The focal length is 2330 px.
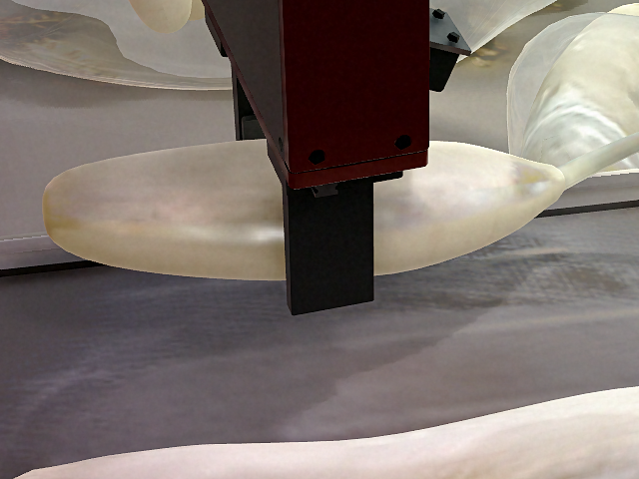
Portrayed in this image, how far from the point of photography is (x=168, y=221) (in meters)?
0.762

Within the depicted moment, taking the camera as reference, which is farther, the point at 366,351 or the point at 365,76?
the point at 366,351

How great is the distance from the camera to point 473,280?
84.6cm

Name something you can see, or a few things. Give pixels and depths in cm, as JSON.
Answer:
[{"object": "white radish", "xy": [180, 234], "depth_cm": 76.3}]

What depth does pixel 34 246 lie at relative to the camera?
2.788ft

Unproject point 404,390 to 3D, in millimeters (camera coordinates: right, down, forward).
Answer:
(29, 51, 789)

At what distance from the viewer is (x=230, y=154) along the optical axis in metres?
0.774

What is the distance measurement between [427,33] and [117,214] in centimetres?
13.8

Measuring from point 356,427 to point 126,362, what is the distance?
3.36 inches

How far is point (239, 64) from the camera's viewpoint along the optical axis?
0.742m

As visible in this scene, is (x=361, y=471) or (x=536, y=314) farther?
(x=536, y=314)

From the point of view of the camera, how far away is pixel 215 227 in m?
0.763

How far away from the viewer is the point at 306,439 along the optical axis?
76.5 centimetres

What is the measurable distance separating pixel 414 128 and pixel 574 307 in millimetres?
162

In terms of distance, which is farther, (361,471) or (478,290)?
(478,290)

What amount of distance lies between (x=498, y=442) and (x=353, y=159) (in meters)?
0.095

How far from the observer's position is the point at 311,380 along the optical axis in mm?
793

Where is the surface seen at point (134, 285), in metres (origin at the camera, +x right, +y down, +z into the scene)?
(-0.067, 0.017, 0.837)
